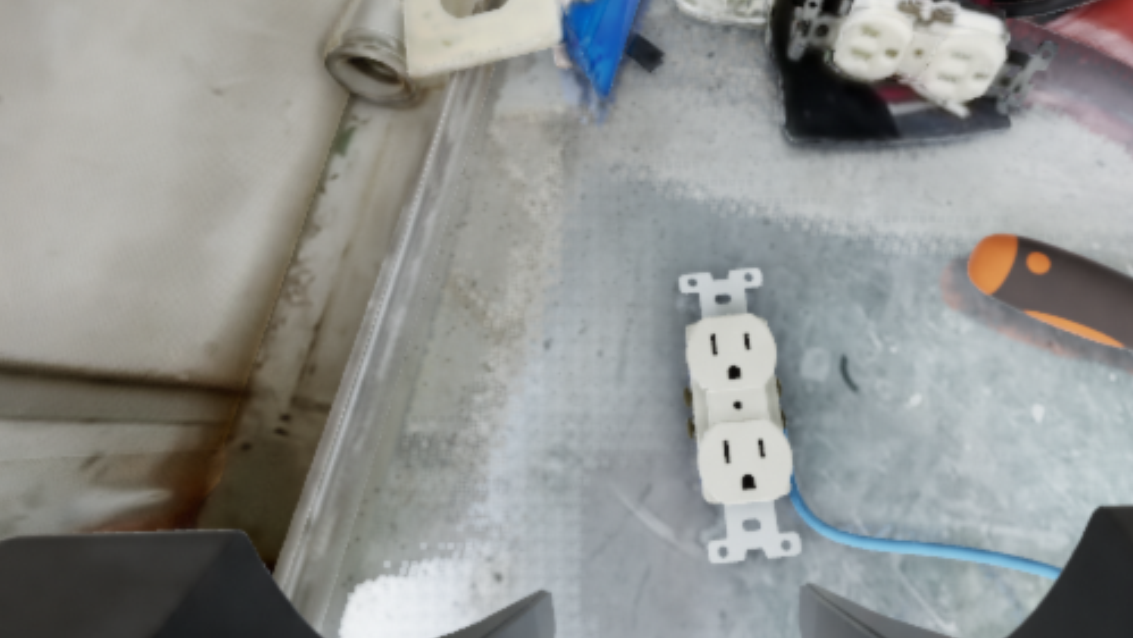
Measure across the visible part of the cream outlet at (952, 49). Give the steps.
Actual size ≈ 10.4 cm
Opposite edges: (804, 20), (1044, 68)
Apparent size = √((1044 - 804)² + (68 - 20)²) = 245 px
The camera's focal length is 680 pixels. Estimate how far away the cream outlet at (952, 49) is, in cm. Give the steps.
Depth = focal length × actual size / apparent size = 680 × 10.4 / 245 = 28.9 cm
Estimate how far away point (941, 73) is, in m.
0.300
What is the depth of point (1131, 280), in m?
0.265
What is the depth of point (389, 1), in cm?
31.5
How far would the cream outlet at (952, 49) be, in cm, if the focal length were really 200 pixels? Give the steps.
Depth = focal length × actual size / apparent size = 200 × 10.4 / 245 = 8.5 cm
